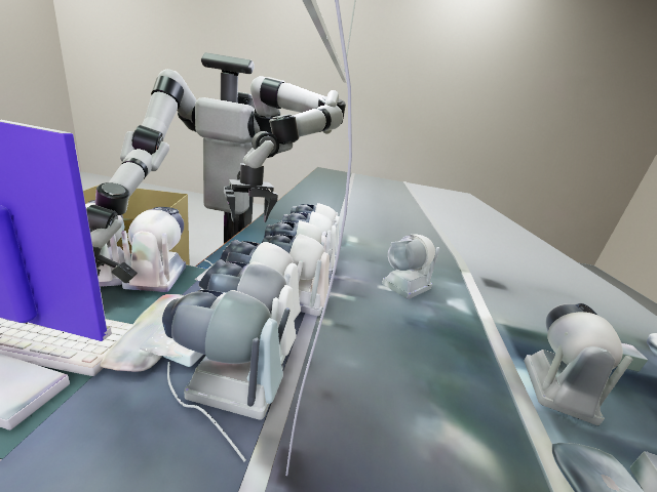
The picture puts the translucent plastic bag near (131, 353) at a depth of 0.544 meters.
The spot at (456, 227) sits 1.805 meters from the camera.
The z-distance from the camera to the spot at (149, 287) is 0.762 meters.
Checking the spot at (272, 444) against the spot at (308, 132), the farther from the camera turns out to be the spot at (308, 132).
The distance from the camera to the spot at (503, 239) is 1.717 meters.
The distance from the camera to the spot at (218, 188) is 1.173 meters.
